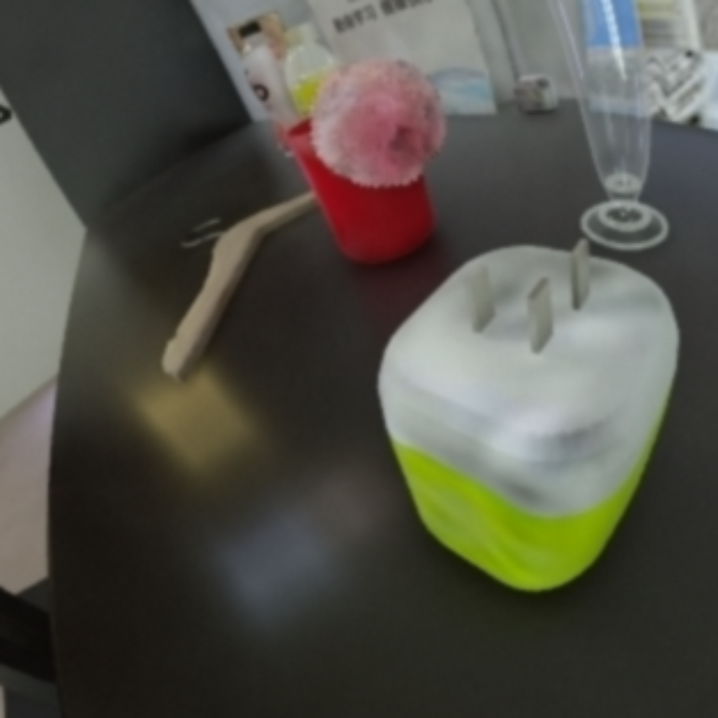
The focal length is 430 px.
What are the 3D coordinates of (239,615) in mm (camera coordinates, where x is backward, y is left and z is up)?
(-123, 37, -87)

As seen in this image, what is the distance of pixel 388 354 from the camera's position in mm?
89

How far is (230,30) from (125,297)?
0.435 m

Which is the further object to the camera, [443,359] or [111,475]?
[111,475]

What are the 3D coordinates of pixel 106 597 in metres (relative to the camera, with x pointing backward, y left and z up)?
(-0.138, 0.100, -0.103)

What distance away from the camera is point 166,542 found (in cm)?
15.4

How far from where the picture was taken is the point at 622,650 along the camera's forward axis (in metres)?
0.081

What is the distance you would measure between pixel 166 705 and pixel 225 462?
10.6 centimetres

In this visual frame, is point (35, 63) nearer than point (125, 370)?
No

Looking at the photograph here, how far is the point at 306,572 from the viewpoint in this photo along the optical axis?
130 millimetres

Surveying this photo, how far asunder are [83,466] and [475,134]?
0.439 metres

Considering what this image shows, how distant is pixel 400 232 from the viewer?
240 mm

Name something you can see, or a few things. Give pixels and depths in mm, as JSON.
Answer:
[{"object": "white paper bag", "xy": [416, 8], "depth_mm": 373}, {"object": "pink flower", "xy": [414, 127], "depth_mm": 157}, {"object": "small translucent cube", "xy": [526, 88], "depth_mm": 359}, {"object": "clear stem glass", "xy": [606, 21], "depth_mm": 119}, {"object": "beige coat hanger", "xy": [225, 271], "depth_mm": 310}]

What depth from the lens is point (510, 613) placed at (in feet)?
0.333

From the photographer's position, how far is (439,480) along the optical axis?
0.276 feet

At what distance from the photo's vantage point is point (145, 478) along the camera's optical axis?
185 millimetres

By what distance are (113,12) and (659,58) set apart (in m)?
1.291
